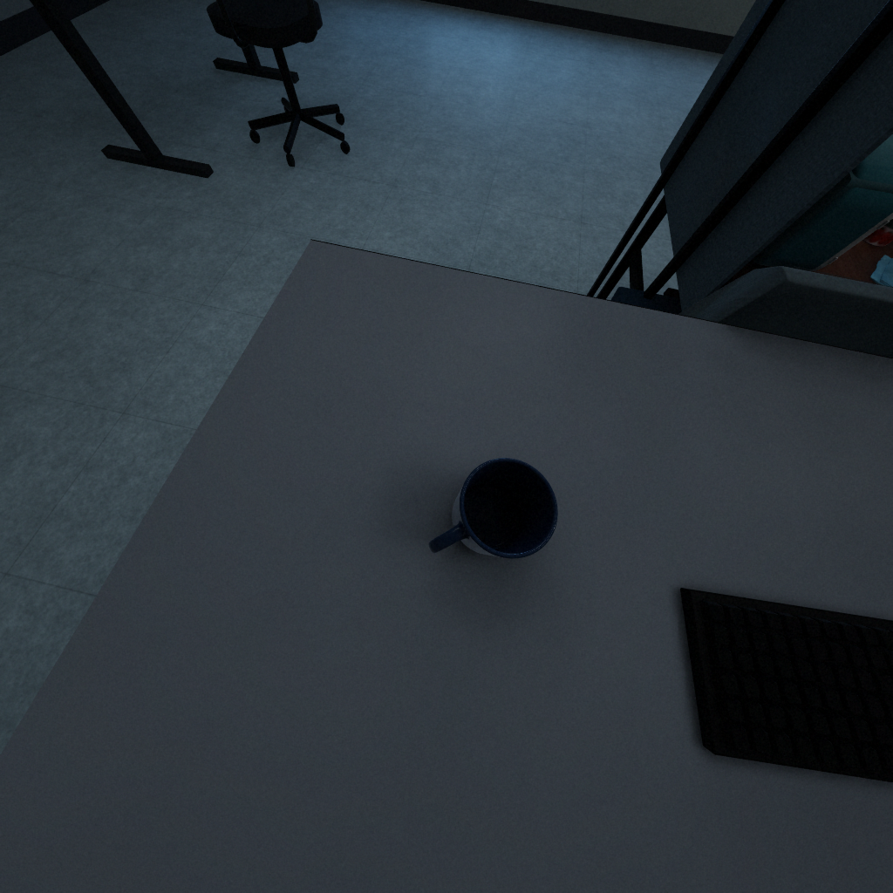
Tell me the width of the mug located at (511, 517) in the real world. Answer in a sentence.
To fit around the mug located at (511, 517), the fingers should spread 8.8 cm.
